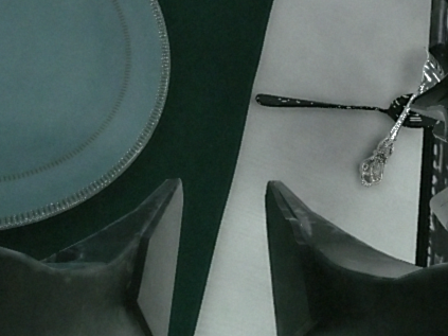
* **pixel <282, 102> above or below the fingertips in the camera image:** above
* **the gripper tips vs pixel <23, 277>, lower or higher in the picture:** higher
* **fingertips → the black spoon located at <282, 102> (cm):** 20
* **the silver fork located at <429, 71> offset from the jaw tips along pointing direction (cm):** 24
